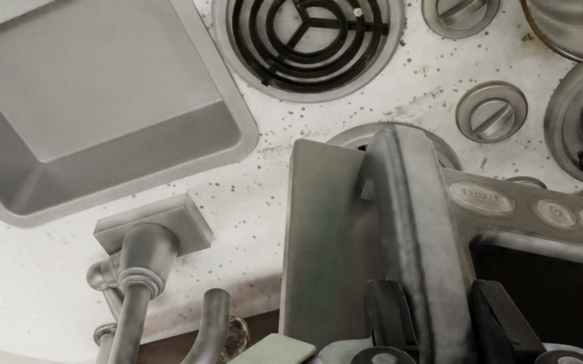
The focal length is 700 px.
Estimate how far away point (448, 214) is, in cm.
18.4
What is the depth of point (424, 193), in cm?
18.6
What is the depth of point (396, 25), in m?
0.479
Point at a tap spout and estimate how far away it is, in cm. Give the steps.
Pixel: (212, 334)
Edge pixels: (199, 325), (227, 335)
Apparent size = sqrt((227 - 199)**2 + (335 - 325)**2) = 30 px
Real size ~ 1.9 cm
Depth = focal length * real size / apparent size = 700 * 1.9 / 30 = 44.3 cm
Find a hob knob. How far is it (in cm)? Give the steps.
Pixel: (487, 116)
Edge pixels: (468, 118), (515, 118)
Apparent size = 515 - 468 = 47 px
Real size ~ 3.5 cm
Depth = focal length * real size / apparent size = 700 * 3.5 / 47 = 52.1 cm
